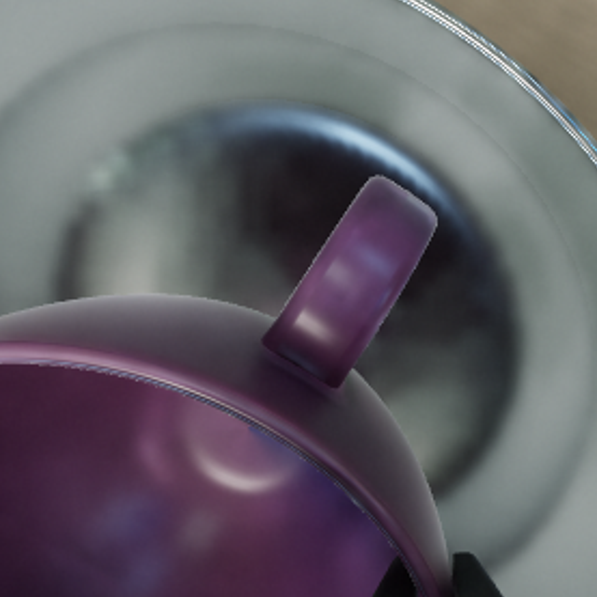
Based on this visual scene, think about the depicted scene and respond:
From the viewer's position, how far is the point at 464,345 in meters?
0.176

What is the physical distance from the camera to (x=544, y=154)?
112 millimetres

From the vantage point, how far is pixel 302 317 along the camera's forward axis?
94 millimetres

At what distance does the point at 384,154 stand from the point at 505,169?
34 millimetres

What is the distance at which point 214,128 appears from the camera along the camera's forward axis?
0.170 meters

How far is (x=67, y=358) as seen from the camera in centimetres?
8.6

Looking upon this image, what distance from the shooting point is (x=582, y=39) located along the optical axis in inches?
6.11

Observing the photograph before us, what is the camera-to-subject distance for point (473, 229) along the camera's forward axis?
0.161 metres

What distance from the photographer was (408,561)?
8.5 cm

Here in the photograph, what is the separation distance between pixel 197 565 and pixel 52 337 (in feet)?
0.306

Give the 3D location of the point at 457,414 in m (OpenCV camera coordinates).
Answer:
(0.043, 0.031, 0.182)

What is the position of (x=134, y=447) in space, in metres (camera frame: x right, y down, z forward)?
(-0.034, 0.033, 0.164)

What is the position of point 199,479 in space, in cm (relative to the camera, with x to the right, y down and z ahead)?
(-2.1, 4.2, 16.9)

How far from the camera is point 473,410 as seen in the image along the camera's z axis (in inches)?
7.08
